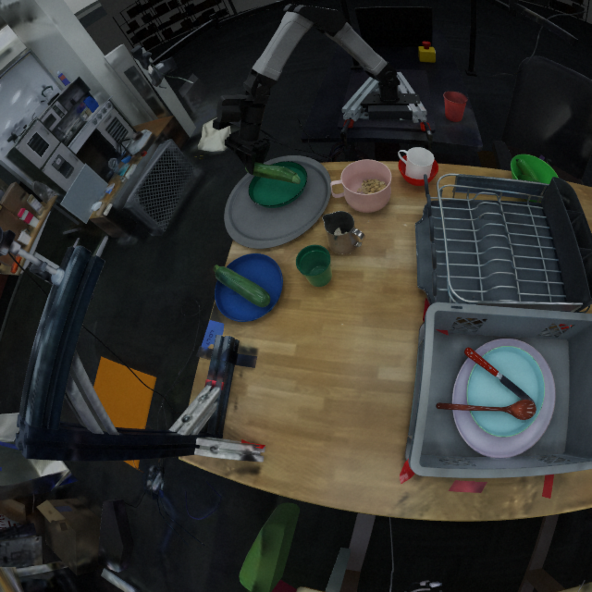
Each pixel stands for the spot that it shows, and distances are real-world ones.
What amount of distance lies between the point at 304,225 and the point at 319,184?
14.8 cm

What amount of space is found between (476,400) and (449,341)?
5.44 inches

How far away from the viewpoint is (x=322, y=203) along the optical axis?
0.777 meters

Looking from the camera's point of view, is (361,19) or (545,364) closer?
(545,364)

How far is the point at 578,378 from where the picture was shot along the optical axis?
1.300ft

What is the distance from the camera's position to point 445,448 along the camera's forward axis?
474 millimetres

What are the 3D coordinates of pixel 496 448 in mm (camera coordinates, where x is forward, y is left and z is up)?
(437, -397, -302)

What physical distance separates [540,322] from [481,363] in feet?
0.475

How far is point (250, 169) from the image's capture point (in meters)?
0.784

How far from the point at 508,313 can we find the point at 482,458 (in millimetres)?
283

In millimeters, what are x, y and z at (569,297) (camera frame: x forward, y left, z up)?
(430, -571, -3)

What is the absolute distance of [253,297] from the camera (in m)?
0.675

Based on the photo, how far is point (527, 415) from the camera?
1.414ft

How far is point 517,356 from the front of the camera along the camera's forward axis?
48.8 cm

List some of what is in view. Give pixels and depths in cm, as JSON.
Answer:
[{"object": "dark grey holder", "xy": [561, 206], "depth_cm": 44.0}, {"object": "black rectangular panel", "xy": [401, 25], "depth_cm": 89.1}, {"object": "turquoise plate", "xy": [524, 373], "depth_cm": 47.1}, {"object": "green cup", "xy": [306, 261], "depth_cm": 67.4}, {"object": "large grey tray", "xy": [315, 197], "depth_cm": 79.2}]

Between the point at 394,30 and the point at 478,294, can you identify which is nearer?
the point at 478,294

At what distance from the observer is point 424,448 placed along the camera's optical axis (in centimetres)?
48.7
